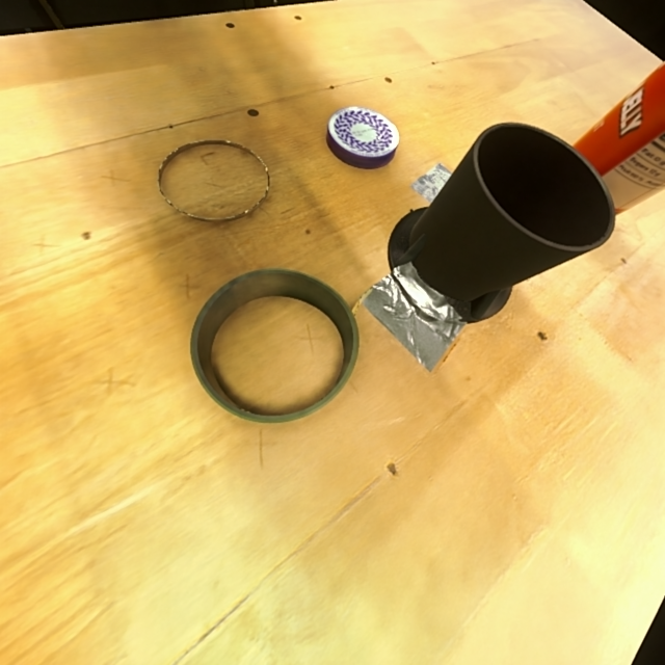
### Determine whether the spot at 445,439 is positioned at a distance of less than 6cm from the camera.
no

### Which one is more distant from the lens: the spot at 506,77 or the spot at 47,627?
the spot at 506,77

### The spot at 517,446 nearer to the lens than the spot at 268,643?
no

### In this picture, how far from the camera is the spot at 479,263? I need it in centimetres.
11cm

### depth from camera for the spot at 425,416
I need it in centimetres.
13cm

